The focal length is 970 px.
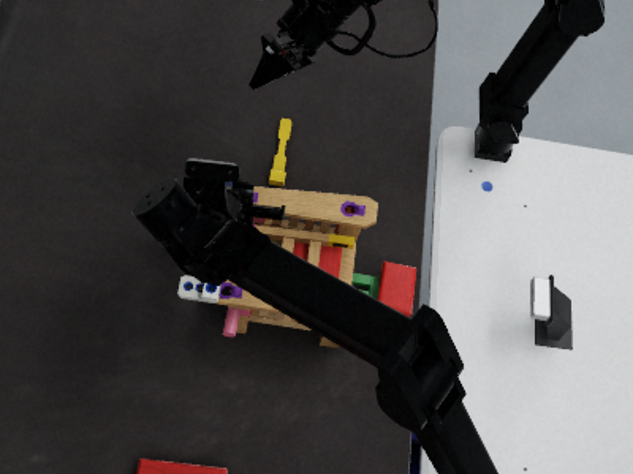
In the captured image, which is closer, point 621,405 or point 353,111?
point 621,405

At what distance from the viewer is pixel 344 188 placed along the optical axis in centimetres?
152.1

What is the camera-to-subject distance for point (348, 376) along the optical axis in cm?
139.1

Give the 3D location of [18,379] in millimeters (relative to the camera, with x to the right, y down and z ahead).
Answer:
(-402, 193, 1329)

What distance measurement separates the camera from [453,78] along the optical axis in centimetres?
256.9

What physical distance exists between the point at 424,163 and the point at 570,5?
0.434 meters

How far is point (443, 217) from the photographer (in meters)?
1.507

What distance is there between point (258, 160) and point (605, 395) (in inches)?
24.98

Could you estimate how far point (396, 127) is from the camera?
5.195 feet

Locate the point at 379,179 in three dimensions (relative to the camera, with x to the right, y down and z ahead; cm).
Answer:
(9.9, -9.2, 153.7)

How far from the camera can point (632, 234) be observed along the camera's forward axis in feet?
5.058

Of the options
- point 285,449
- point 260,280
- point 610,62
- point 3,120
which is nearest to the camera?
point 260,280

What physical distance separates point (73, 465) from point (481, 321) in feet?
2.000

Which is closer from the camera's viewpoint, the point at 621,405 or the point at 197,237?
the point at 197,237

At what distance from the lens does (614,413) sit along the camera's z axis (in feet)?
4.622

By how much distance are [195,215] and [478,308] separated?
0.531 metres

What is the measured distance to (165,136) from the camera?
1.519m
